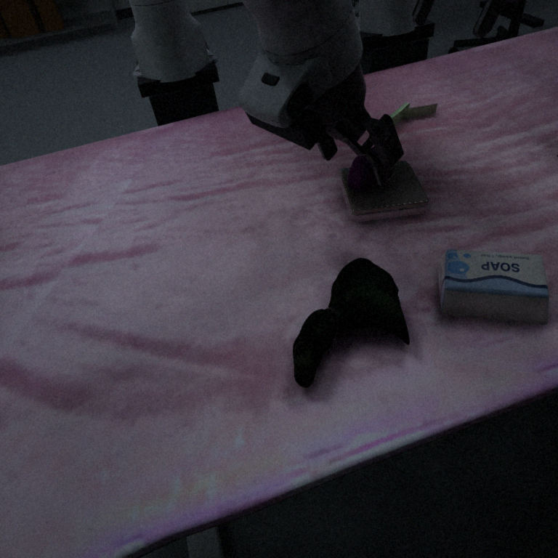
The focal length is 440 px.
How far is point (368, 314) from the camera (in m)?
0.427
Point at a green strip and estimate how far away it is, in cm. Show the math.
Pixel: (420, 110)
Endpoints: (404, 111), (435, 110)
Size in the image = sqrt((435 - 404)**2 + (111 - 110)**2) = 31 px
Actual size ~ 5.6 cm
Distance = focal length * actual size / size in the image = 440 * 5.6 / 31 = 79.5 cm
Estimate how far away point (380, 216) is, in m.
0.573
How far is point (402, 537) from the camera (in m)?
0.974
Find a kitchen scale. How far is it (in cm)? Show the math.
Pixel: (387, 197)
Endpoints: (343, 196), (421, 185)
Size in the image = sqrt((421 - 343)**2 + (196 - 185)**2) = 79 px
Actual size ~ 10.2 cm
Distance = focal length * actual size / size in the image = 440 * 10.2 / 79 = 56.8 cm
